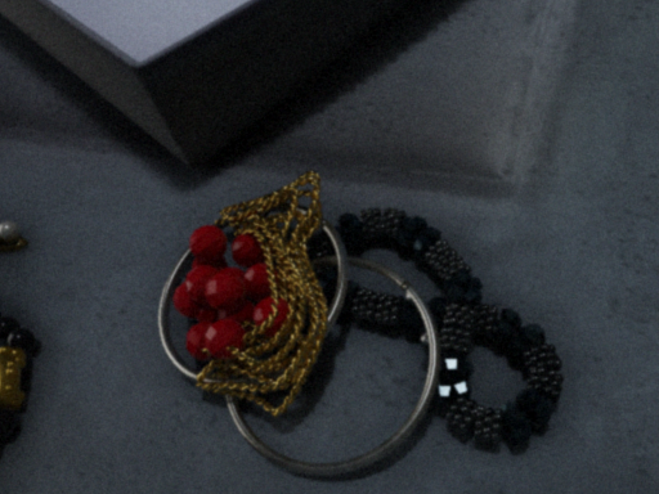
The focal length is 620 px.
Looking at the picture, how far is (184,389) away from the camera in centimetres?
14.6

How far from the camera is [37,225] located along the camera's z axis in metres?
0.18

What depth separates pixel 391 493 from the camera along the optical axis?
12.5 centimetres

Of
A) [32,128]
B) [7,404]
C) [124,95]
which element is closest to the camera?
[7,404]

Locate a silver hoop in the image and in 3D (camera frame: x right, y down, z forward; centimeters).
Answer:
(352, 463), at (0.5, 4.5, 12.4)

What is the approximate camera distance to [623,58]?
0.19 meters

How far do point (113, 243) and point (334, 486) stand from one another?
9.2 cm

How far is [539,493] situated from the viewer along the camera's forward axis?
0.397ft

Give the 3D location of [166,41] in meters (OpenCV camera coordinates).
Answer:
(-0.055, -0.069, 0.215)

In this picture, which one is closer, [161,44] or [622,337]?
[622,337]

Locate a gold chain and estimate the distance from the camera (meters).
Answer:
[231, 315], 0.140 meters

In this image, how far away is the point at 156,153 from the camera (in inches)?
7.56

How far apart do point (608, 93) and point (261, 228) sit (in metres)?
0.11

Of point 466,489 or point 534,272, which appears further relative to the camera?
point 534,272

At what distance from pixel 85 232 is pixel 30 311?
0.088 feet

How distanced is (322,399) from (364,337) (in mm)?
18

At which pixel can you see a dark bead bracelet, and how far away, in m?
[465,317], 0.134 m

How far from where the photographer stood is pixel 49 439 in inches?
5.66

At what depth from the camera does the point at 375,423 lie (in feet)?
0.44

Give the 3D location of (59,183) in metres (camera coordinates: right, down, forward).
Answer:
(-0.081, -0.019, 0.191)
